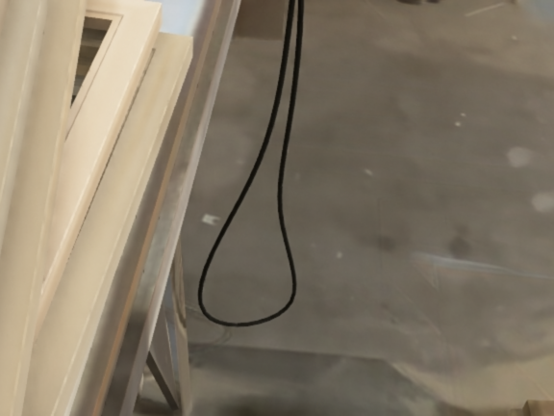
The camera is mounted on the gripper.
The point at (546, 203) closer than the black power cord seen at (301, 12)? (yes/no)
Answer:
no
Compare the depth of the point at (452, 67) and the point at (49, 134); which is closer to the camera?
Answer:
the point at (49, 134)
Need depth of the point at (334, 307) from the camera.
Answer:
144.8 cm
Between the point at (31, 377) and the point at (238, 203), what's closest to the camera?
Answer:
the point at (31, 377)
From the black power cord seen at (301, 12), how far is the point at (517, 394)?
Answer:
81.5 cm
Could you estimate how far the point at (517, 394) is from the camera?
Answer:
135.9 cm
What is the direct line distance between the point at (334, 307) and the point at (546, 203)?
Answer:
51.1 cm
